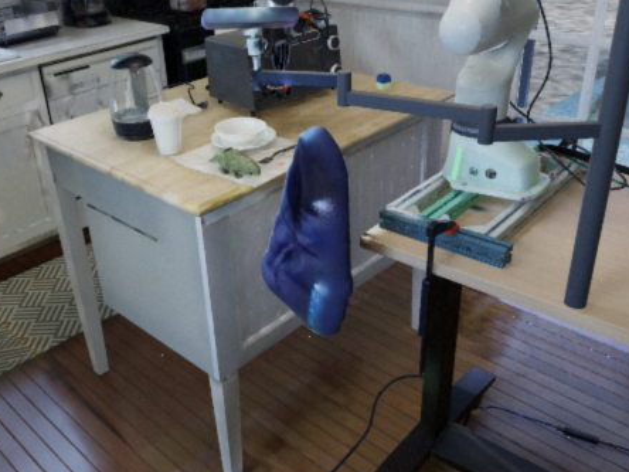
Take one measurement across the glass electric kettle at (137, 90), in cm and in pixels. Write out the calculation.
True span ≈ 22.4 cm
Opposite edges: (137, 52), (137, 137)
Span in pixels = 137 − 52 = 85 px
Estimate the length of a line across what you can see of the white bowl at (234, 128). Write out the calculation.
True span ≈ 12.2 cm
Opposite edges: (217, 132), (264, 132)
Span in pixels = 264 − 217 = 47 px
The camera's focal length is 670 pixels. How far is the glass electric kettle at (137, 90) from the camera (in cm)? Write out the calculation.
Depth = focal length × true span / span in pixels = 670 × 22.4 / 85 = 176.6 cm
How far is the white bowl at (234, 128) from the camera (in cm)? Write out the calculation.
Depth = focal length × true span / span in pixels = 670 × 12.2 / 47 = 173.9 cm
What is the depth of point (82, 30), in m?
3.211
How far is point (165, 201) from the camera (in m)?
1.568
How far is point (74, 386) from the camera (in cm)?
230.6
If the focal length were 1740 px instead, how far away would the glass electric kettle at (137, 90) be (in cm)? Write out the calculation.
Depth = focal length × true span / span in pixels = 1740 × 22.4 / 85 = 458.5 cm
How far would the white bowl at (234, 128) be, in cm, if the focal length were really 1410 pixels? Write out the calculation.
Depth = focal length × true span / span in pixels = 1410 × 12.2 / 47 = 366.0 cm
